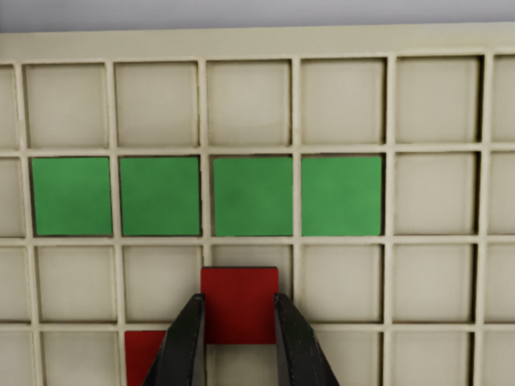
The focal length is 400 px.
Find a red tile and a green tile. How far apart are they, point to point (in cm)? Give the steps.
Red tile: at (245, 312), depth ~ 12.6 cm
Green tile: at (253, 205), depth ~ 12.6 cm
Gap in the image plane ~ 3.4 cm
Depth gap = 12.6 - 12.6 = 0.0 cm
Distance = sqrt(gap in the image plane**2 + depth gap**2) = sqrt(3.4**2 + 0.0**2) = 3.4 cm
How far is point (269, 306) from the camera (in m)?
0.126
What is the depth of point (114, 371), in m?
0.135
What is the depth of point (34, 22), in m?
0.129
